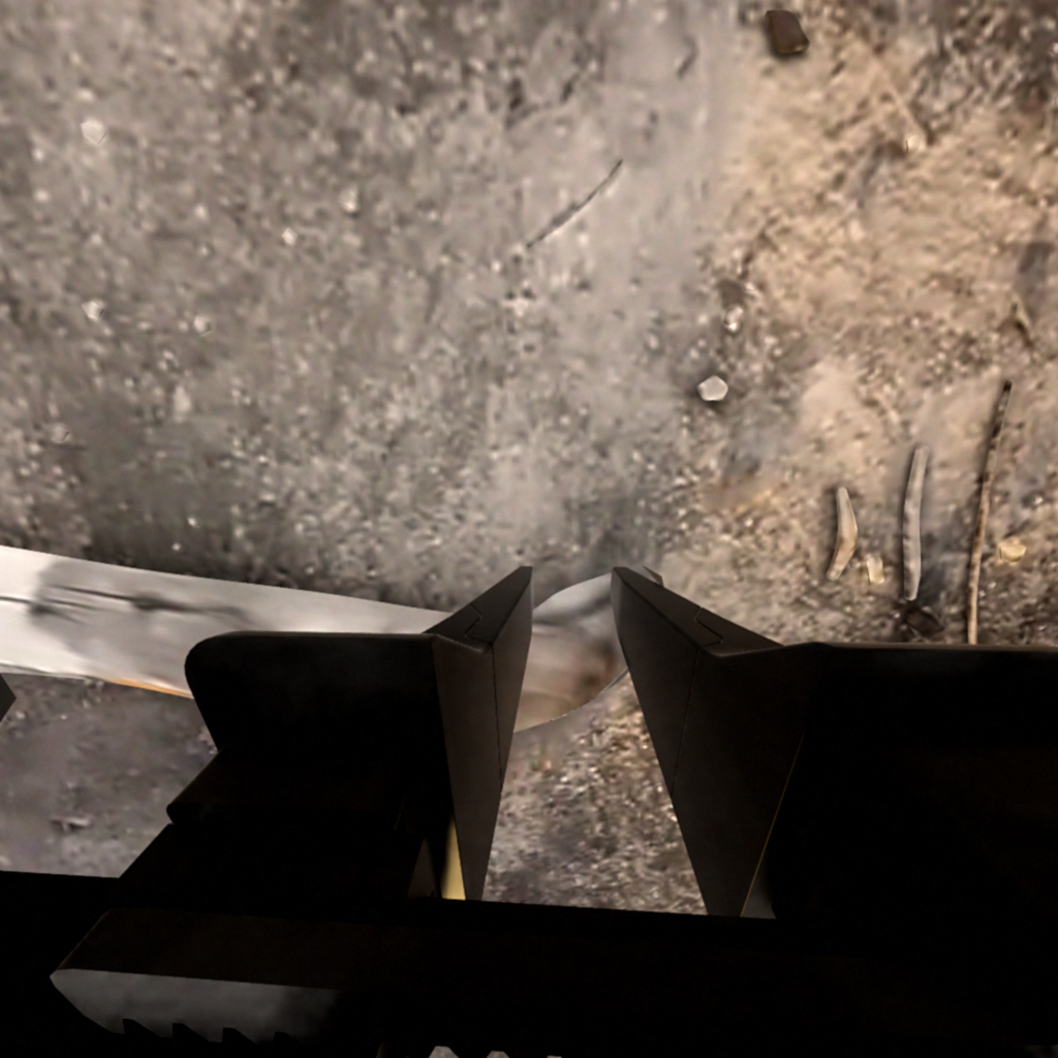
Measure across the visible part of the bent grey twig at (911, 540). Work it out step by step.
True size ≈ 8.1 cm
Edges: (908, 599), (918, 447)
Size in pixels = √((918 - 908)² + (599 - 447)²) = 152 px
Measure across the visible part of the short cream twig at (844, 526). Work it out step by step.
True size ≈ 4.3 cm
Edges: (839, 575), (848, 495)
Size in pixels = √((848 - 839)² + (575 - 495)²) = 81 px
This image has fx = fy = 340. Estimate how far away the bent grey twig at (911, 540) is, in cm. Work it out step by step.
Depth = focal length · true size / size in pixels = 340 · 8.1 / 152 = 18.1 cm
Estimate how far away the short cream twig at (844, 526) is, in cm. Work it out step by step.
Depth = focal length · true size / size in pixels = 340 · 4.3 / 81 = 18.0 cm
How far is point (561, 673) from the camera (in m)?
0.16
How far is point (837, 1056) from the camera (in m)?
0.02
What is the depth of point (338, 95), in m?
0.14
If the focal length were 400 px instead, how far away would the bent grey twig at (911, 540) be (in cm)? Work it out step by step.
Depth = focal length · true size / size in pixels = 400 · 8.1 / 152 = 21.3 cm
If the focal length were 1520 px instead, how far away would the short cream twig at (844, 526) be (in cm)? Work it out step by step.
Depth = focal length · true size / size in pixels = 1520 · 4.3 / 81 = 80.7 cm
